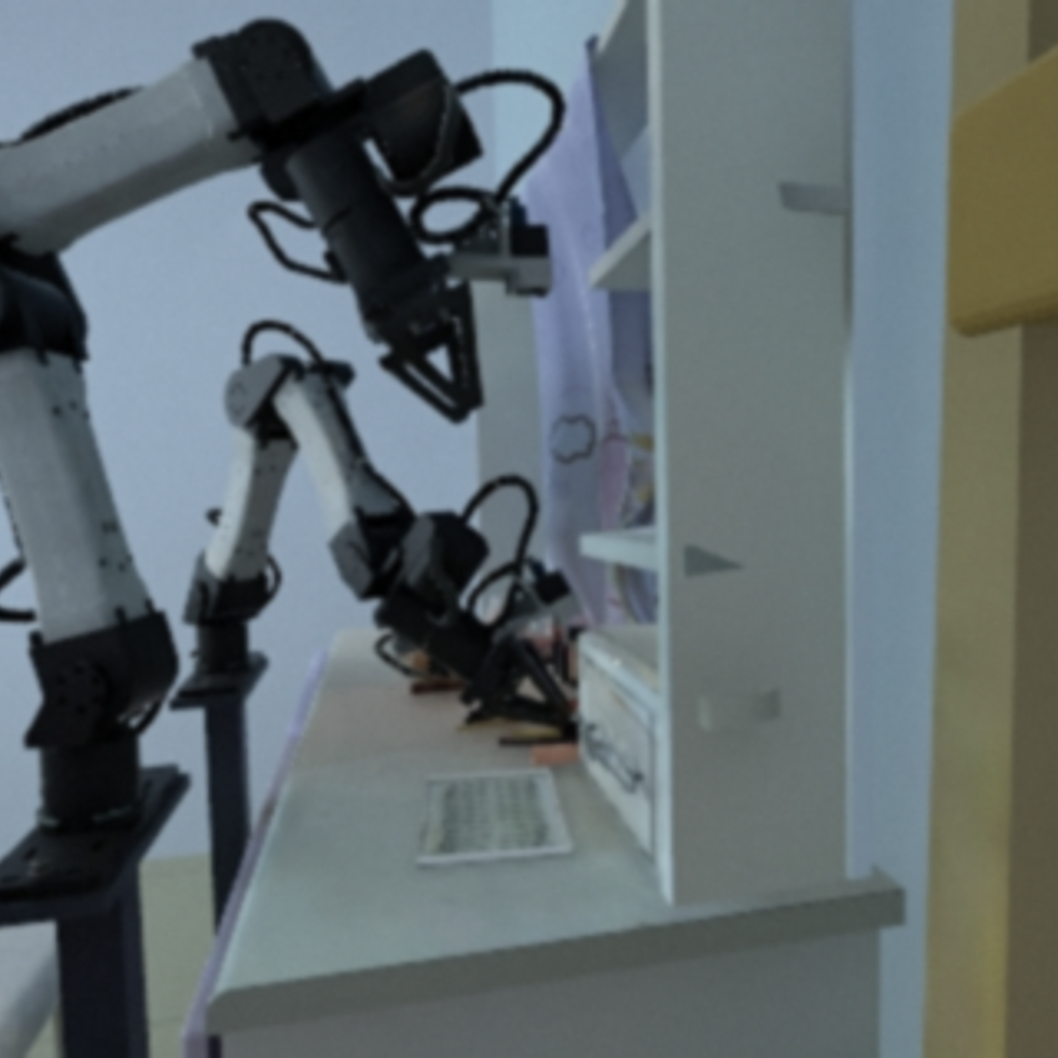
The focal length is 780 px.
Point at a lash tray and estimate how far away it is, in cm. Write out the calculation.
Position in the image: (490, 824)
Endpoints: (420, 822), (561, 811)
Span in the image = √((561 − 420)² + (822 − 811)²) = 141 px
Physical span ≈ 10.4 cm
Distance = focal length × physical span ÷ span in the image = 780 × 10.4 ÷ 141 = 57.5 cm
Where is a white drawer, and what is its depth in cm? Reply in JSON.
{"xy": [623, 712], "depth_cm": 56.1}
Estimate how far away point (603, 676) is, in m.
0.60
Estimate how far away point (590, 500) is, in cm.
102.4
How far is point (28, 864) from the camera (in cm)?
49.7
